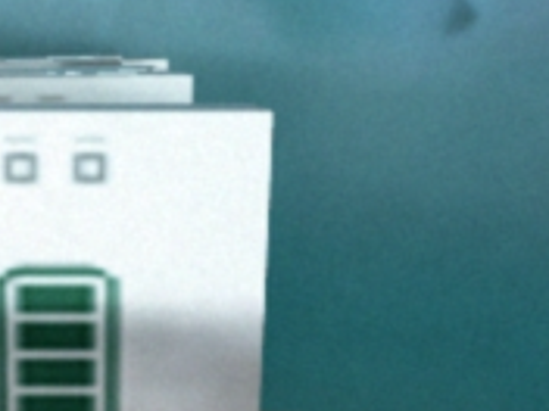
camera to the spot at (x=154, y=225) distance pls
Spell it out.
fourteen centimetres
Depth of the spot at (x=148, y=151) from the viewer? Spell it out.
fourteen centimetres
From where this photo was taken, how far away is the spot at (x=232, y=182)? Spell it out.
fourteen centimetres
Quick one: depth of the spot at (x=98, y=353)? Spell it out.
fifteen centimetres
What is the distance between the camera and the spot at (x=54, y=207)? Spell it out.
fourteen centimetres
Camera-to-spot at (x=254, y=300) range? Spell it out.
fifteen centimetres
